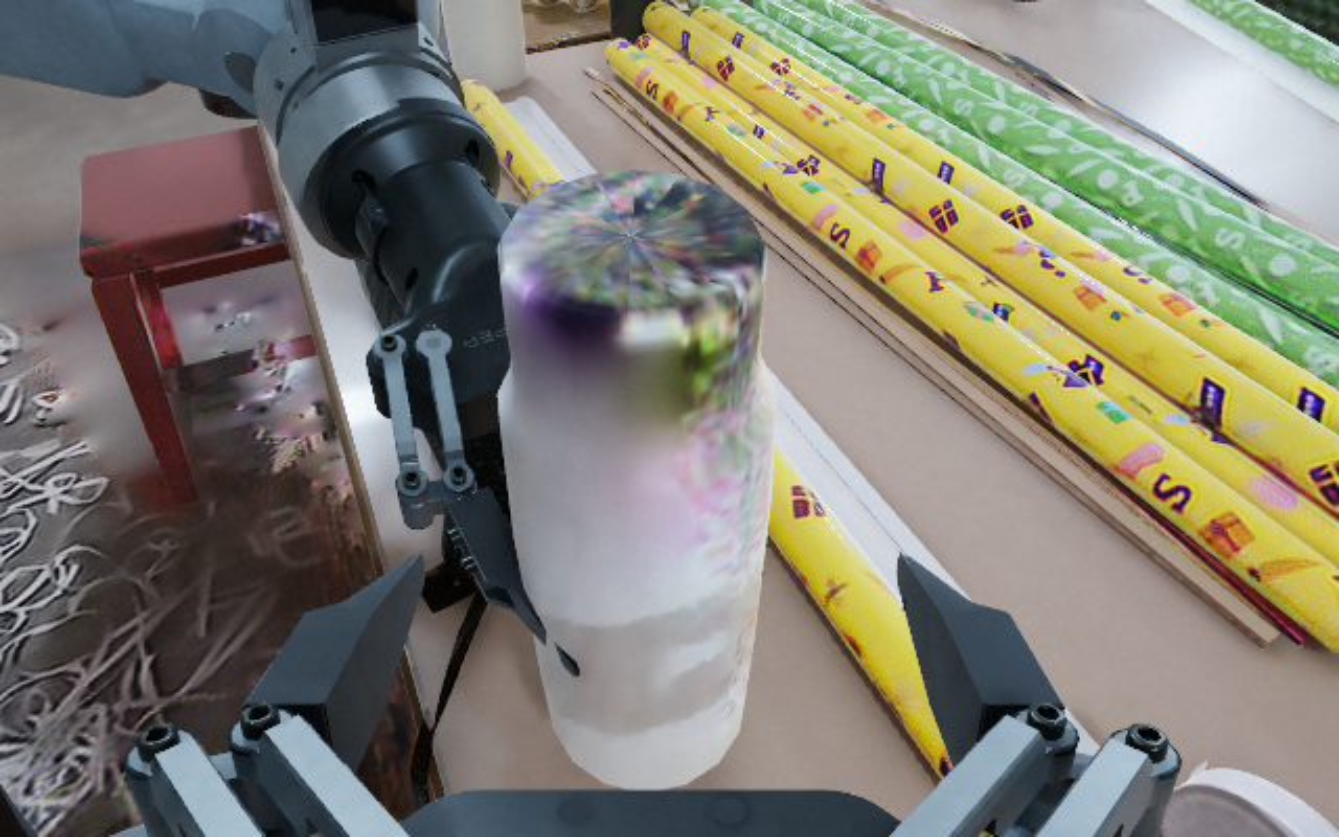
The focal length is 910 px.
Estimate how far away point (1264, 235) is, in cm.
53.4
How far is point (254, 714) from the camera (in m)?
0.133
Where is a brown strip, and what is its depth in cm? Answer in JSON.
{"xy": [1088, 488], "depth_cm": 45.5}
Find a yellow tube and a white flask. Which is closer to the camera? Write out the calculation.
Yellow tube: at (1032, 273), depth ≈ 52.5 cm
White flask: at (687, 492), depth ≈ 19.8 cm
Compare the depths: 19.8 < 52.5
Closer to the camera: white flask
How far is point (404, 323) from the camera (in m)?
0.294
